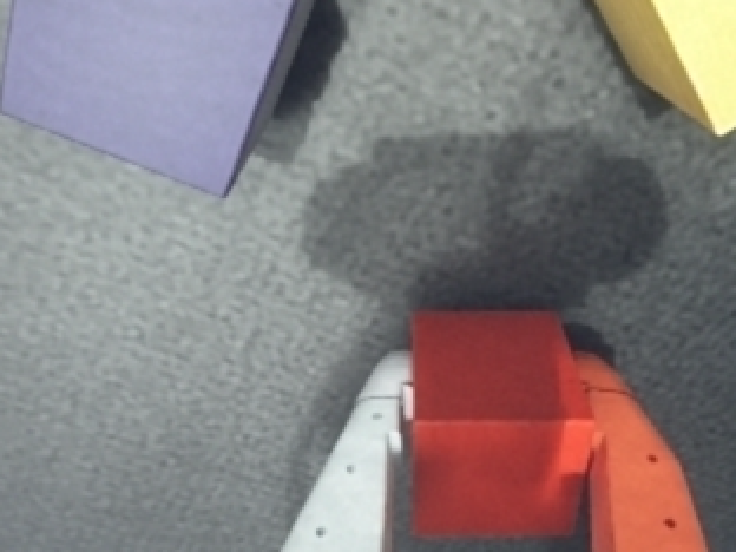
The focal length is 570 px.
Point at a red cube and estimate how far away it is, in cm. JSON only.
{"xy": [508, 442], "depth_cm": 9.4}
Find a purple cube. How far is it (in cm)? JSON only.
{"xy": [180, 3], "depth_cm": 6.4}
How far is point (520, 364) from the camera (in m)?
0.10
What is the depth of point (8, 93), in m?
0.07
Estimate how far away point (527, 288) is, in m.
0.12
